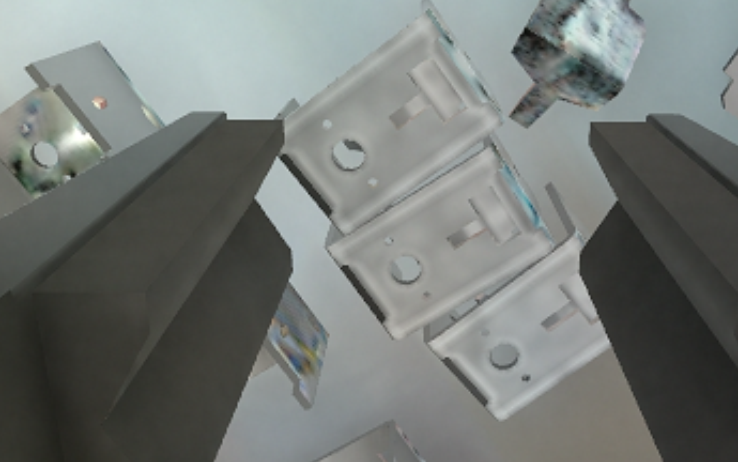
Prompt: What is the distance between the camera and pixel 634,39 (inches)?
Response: 5.9 inches

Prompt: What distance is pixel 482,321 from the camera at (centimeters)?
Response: 14.3 centimeters

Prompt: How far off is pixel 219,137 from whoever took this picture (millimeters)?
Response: 98 millimeters

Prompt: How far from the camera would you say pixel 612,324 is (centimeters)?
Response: 9.0 centimeters

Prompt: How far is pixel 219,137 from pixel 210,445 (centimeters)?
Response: 4.0 centimeters

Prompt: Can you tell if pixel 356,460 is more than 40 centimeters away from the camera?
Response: no

